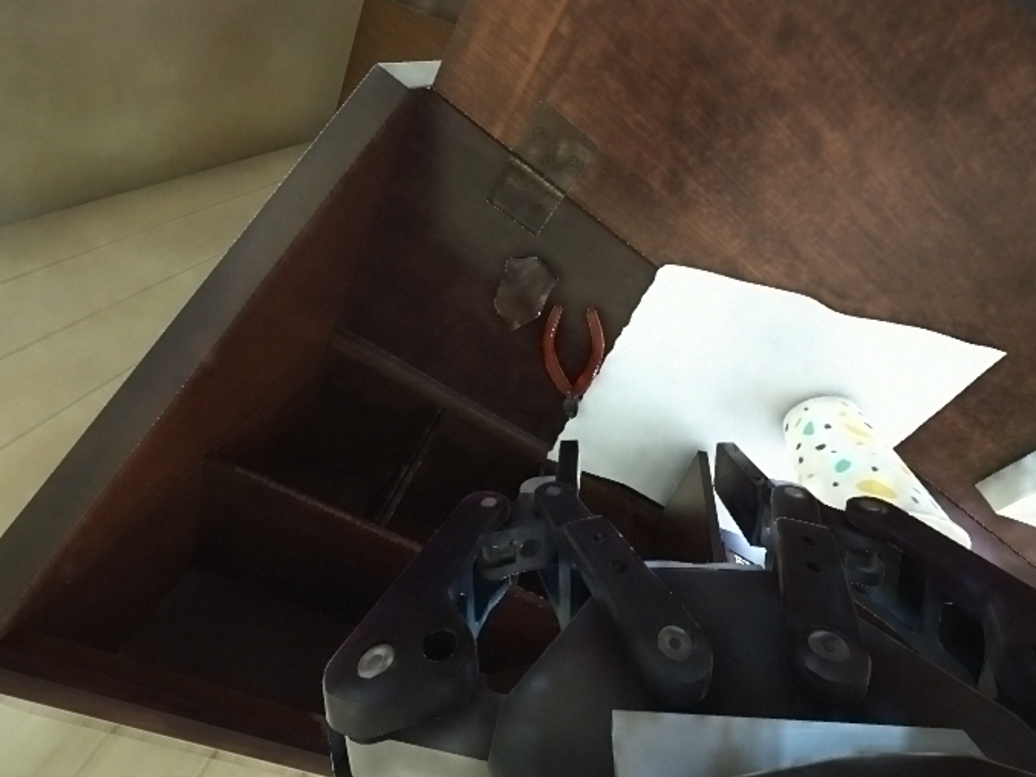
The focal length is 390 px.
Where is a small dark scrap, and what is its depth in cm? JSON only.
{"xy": [524, 282], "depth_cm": 29.3}
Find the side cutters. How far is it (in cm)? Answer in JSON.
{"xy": [589, 373], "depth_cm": 33.2}
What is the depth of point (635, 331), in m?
0.310
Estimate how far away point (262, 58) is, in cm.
70.3
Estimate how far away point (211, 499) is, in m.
0.296
